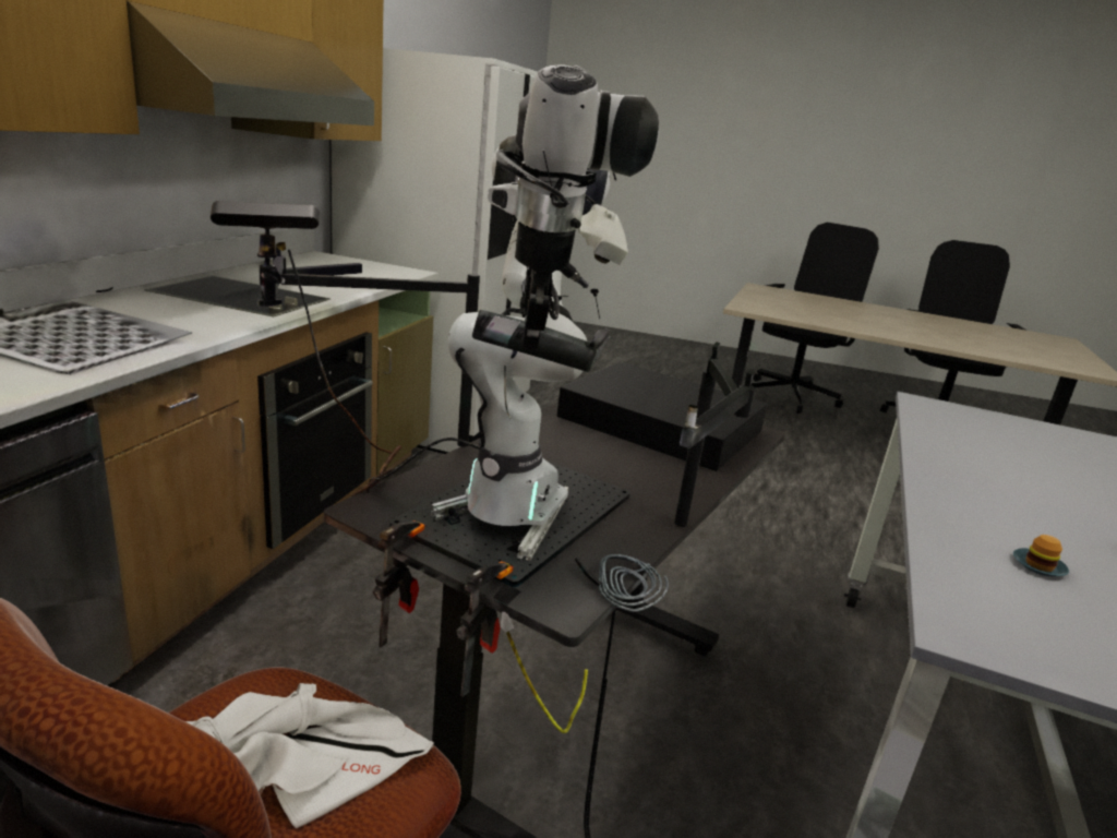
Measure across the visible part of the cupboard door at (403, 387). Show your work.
Actual size ~ 58.4 cm
Edge pixels: (400, 458), (406, 325)
Size in the image = sqrt((406 - 400)**2 + (458 - 325)**2) = 133 px
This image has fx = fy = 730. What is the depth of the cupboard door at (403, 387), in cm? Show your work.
Distance = focal length * actual size / size in the image = 730 * 58.4 / 133 = 320.5 cm
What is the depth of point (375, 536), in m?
1.383
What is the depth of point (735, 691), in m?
2.184
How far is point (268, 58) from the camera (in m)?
2.111
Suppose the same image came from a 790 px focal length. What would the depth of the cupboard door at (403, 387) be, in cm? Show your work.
Distance = focal length * actual size / size in the image = 790 * 58.4 / 133 = 346.9 cm
